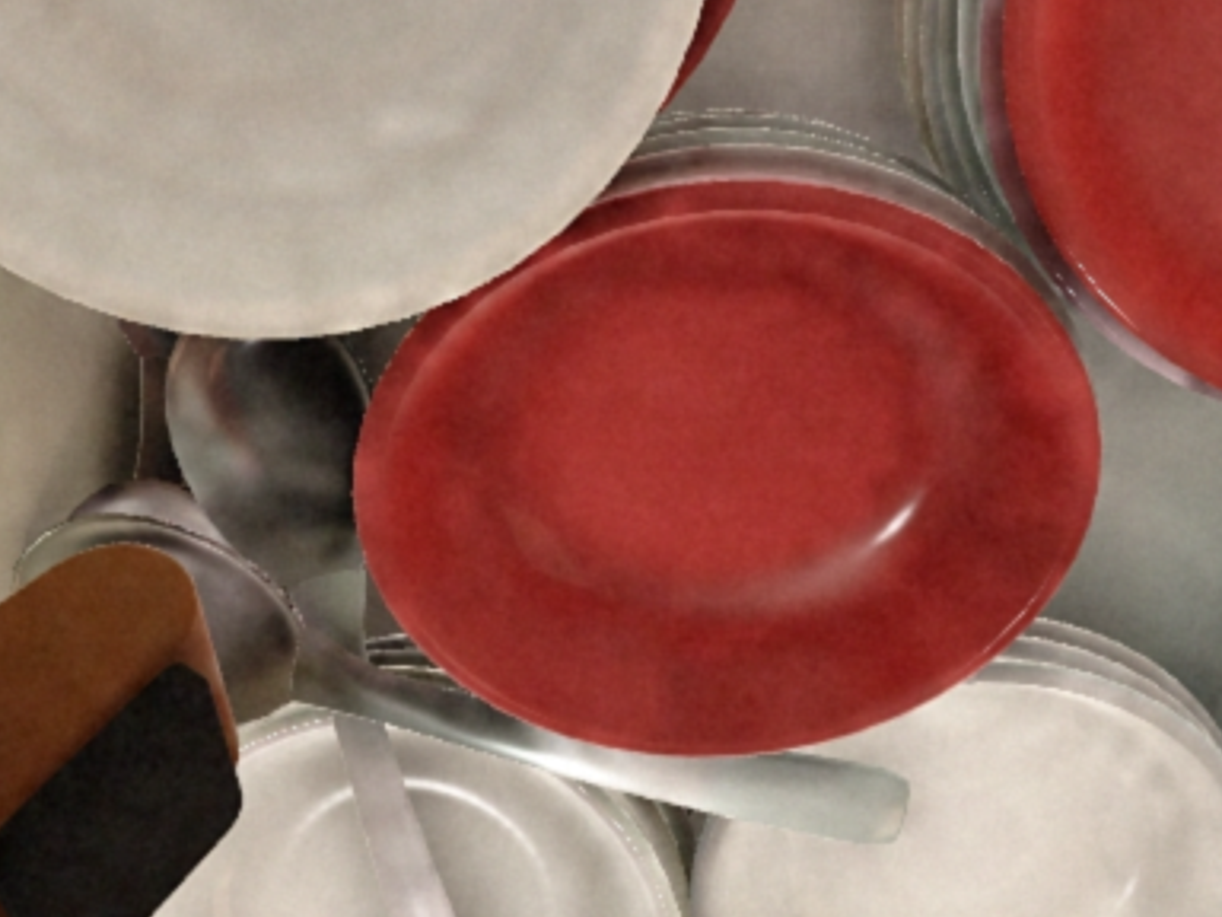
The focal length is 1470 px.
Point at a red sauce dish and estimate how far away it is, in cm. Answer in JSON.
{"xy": [854, 549], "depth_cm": 20.9}
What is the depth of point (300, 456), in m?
0.238
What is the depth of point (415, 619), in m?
0.195
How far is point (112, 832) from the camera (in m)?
0.117
